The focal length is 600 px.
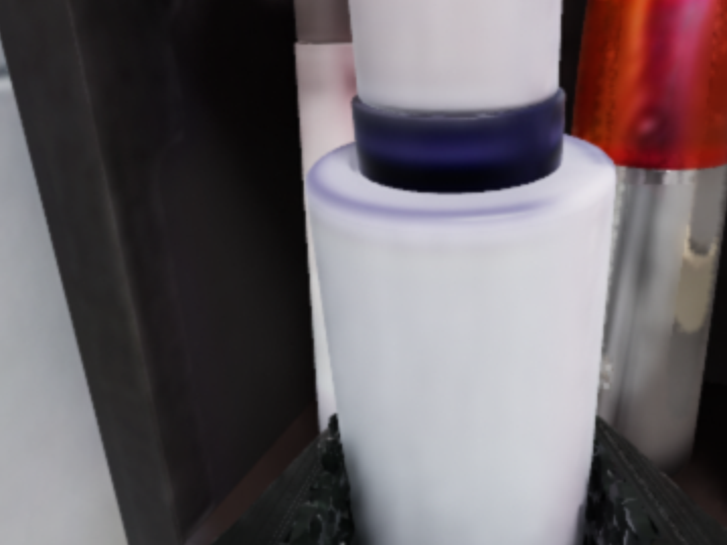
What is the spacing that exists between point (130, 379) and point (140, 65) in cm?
6.2

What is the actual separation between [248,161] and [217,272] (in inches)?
1.08

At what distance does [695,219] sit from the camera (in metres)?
0.118

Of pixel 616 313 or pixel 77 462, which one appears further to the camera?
pixel 77 462

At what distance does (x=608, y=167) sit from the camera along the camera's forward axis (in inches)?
2.46

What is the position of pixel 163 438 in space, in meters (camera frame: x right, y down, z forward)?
(-0.041, 0.034, 0.136)

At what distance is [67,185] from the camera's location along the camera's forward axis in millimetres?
117

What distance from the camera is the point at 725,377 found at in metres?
0.179

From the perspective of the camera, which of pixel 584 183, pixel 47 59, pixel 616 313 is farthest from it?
pixel 616 313

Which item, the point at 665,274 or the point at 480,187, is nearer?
the point at 480,187

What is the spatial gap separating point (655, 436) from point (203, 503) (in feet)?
0.355

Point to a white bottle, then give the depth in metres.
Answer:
[521,229], 0.054 metres

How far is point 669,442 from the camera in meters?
0.140

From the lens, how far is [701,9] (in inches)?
4.00

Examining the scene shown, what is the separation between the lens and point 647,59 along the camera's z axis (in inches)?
4.25

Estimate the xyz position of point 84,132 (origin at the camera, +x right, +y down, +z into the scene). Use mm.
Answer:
(-47, -24, 110)

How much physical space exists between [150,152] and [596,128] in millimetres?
89

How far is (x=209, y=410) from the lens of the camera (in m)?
0.149
